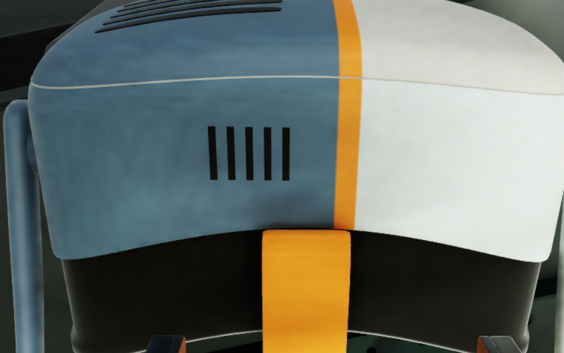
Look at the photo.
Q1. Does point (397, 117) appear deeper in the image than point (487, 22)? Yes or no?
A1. No.

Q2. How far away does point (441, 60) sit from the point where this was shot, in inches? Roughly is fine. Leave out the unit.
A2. 7

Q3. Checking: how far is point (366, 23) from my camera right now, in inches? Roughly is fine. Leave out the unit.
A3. 7

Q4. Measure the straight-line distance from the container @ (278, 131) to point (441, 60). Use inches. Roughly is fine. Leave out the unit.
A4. 2

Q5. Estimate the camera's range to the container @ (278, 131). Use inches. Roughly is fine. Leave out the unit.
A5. 7

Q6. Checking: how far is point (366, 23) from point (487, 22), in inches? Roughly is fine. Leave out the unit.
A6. 2

